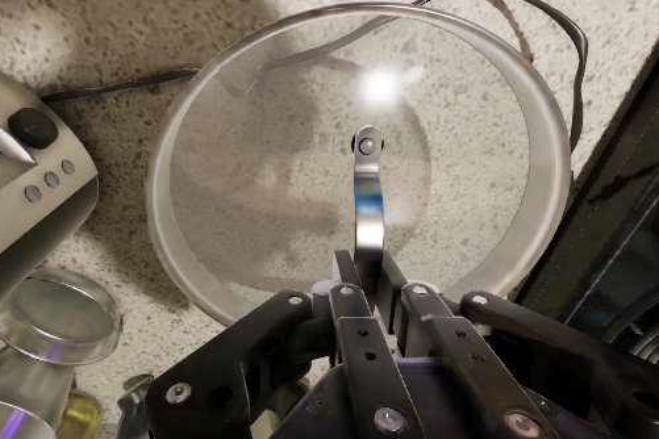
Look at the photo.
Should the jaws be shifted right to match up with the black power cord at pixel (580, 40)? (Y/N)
Y.
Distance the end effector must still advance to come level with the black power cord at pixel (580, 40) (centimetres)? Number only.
9
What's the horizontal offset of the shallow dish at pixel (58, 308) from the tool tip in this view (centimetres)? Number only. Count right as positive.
-29
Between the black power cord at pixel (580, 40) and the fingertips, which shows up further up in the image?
The black power cord at pixel (580, 40).
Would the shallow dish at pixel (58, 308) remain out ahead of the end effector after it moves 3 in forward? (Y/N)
Y.
